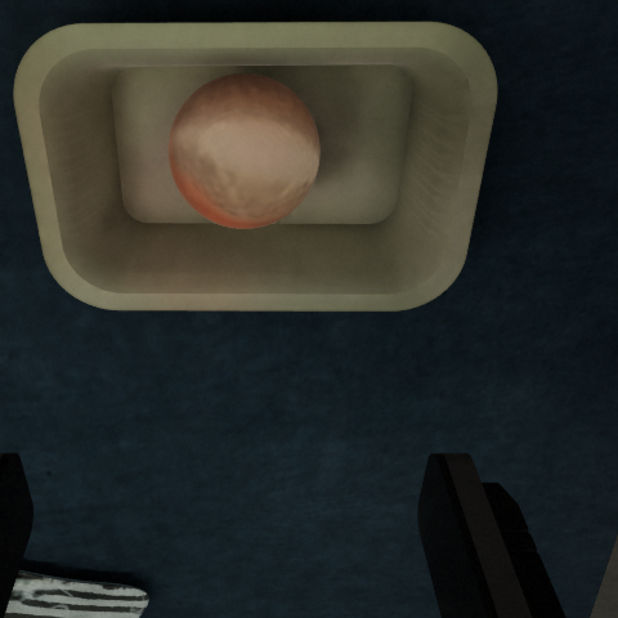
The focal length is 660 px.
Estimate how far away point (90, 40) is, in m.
0.245
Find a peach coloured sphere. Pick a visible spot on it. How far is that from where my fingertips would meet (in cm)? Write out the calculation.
Where the fingertips would meet: pixel (225, 467), depth: about 13.6 cm
Peach coloured sphere: pixel (263, 142), depth: about 25.0 cm
Ahead = object depth - fingertip depth = 25.0 - 13.6 = 11.4 cm
Right of the fingertips: about 1.1 cm
Down from the fingertips: about -9.6 cm
Distance = sqrt(ahead^2 + right^2 + down^2) = sqrt(11.4^2 + 1.1^2 + (-9.6)^2) = 14.9 cm
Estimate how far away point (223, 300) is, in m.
0.310
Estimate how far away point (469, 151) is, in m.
0.270
